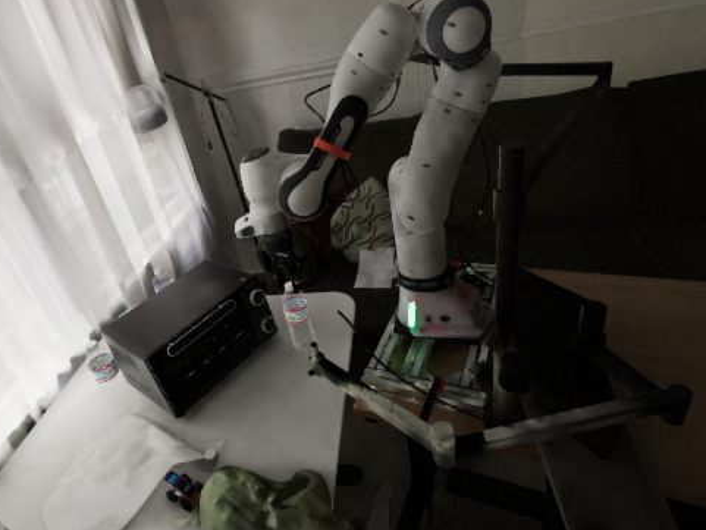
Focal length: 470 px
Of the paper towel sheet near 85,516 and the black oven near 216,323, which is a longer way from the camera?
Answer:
The black oven
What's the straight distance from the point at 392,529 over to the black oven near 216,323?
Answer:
~96.6 cm
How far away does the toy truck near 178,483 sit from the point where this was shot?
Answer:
~87.8 cm
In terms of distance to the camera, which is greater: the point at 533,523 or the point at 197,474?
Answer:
The point at 533,523
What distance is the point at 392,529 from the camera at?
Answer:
~157.2 cm
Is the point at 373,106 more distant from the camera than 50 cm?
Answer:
Yes
